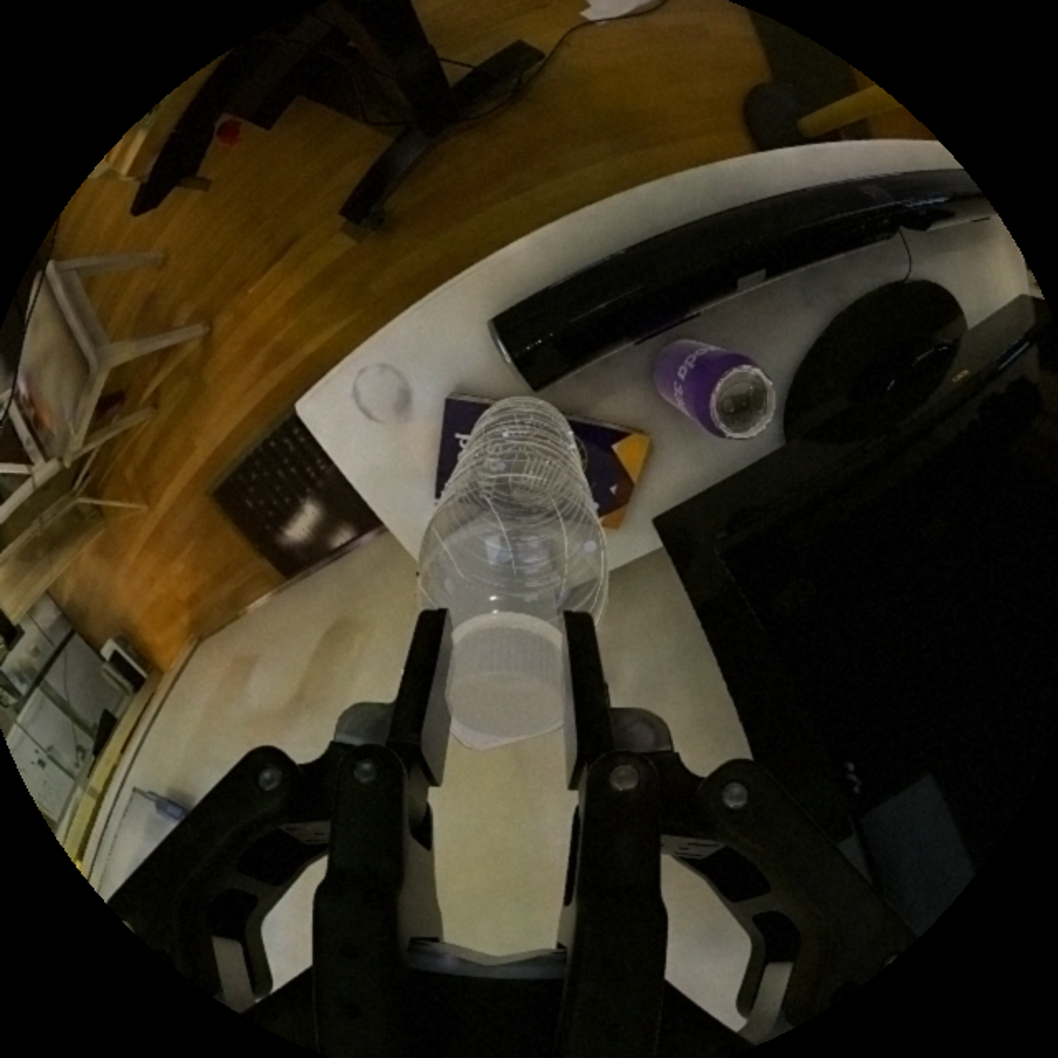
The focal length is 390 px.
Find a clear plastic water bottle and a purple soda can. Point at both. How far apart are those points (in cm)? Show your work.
Clear plastic water bottle: pixel (483, 567), depth ~ 9.5 cm
Purple soda can: pixel (713, 395), depth ~ 22.7 cm
Difference across the image ~ 16.5 cm
Depth difference = 22.7 - 9.5 = 13.2 cm
Distance = sqrt(difference across the image**2 + depth difference**2) = sqrt(16.5**2 + 13.2**2) = 21.1 cm
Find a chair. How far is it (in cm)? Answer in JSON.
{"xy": [146, 344], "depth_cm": 56.6}
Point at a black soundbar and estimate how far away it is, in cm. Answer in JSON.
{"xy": [675, 295], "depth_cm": 22.9}
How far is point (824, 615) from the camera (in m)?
0.197
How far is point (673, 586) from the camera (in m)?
0.462
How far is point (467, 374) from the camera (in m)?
0.337
